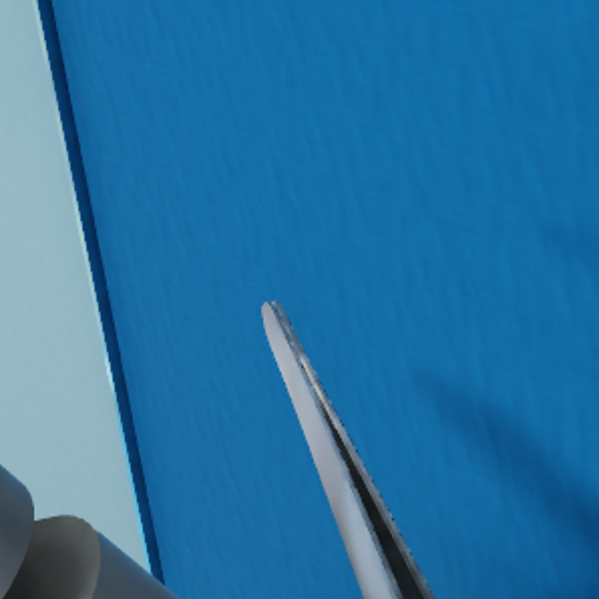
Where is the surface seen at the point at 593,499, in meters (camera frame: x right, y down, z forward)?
(0.051, 0.035, 0.236)

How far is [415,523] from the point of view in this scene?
0.930 ft

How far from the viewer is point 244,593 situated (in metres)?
0.361

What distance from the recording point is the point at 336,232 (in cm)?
26.2

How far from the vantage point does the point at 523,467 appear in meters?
0.248

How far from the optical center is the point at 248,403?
1.039 ft

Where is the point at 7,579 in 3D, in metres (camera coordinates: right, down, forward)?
(-0.014, 0.014, 0.069)

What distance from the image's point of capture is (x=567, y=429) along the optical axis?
0.767 feet

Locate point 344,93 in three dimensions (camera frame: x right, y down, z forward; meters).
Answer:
(0.008, -0.036, 0.243)

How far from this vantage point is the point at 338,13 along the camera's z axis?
236mm

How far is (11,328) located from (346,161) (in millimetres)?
191

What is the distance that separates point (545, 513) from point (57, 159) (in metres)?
0.159

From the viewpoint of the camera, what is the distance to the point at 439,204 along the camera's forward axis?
0.773 feet

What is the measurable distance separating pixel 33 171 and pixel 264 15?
0.124 meters

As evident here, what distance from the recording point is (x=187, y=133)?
0.288 metres
